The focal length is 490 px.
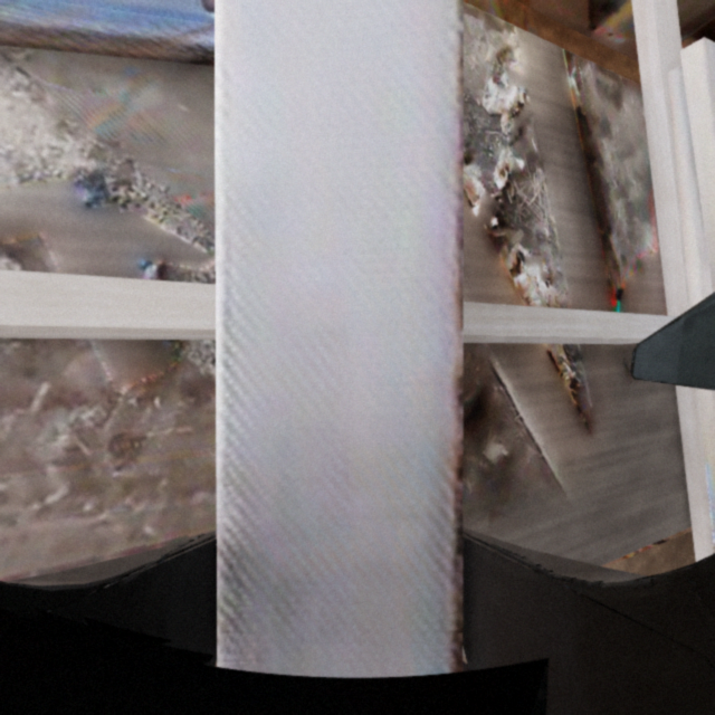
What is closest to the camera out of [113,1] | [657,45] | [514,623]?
[514,623]

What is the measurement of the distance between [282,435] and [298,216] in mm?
47

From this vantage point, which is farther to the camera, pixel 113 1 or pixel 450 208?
pixel 113 1

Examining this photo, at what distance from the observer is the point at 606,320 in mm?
432

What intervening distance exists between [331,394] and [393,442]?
0.017 m

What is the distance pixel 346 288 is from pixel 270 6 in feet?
0.202

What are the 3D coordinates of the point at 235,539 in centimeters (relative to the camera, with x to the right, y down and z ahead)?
(-2.6, 3.9, 10.5)

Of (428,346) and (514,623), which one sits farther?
(428,346)

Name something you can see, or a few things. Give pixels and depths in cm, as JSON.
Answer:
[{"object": "pale wood plank", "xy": [96, 306], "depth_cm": 22.4}]

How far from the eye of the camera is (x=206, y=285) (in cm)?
25.0

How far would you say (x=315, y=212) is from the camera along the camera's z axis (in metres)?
0.104

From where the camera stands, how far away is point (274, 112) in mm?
103

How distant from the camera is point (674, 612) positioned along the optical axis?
4.2 cm

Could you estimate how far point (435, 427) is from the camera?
0.104m

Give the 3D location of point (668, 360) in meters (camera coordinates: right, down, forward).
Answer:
(0.114, 0.001, 0.179)

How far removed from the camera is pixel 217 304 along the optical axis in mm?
104

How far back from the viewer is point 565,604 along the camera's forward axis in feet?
0.199
